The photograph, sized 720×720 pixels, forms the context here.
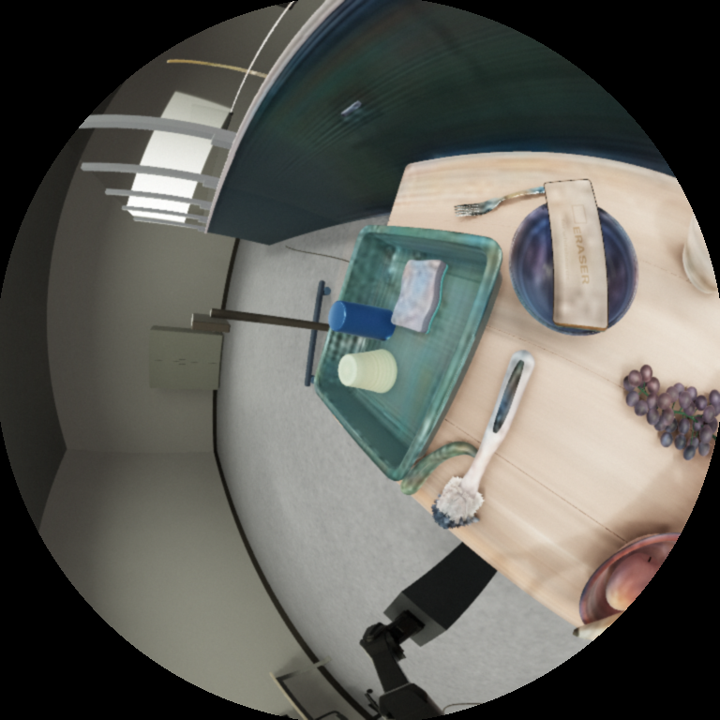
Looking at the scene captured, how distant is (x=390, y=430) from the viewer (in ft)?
1.404

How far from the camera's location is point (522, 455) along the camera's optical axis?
255 millimetres

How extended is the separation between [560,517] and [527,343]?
22.8 centimetres

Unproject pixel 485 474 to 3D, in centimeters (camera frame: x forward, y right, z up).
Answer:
(29.2, 17.2, -15.8)

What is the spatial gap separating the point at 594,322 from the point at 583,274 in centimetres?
4.2

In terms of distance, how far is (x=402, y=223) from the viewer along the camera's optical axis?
1.423ft

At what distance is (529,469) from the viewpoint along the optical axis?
24.5 cm

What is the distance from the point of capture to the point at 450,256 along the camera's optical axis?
1.110 feet

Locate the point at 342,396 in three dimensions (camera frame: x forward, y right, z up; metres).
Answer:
(0.495, -0.034, -0.072)

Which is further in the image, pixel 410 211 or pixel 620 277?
pixel 410 211

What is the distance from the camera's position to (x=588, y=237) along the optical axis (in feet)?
0.446

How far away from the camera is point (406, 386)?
40.7 cm

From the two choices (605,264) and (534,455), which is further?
(534,455)

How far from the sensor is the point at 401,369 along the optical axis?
417 millimetres

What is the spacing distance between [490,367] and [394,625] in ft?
1.785

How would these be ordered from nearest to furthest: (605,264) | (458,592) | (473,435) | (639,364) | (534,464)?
(605,264) < (639,364) < (534,464) < (473,435) < (458,592)

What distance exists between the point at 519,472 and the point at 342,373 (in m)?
0.307
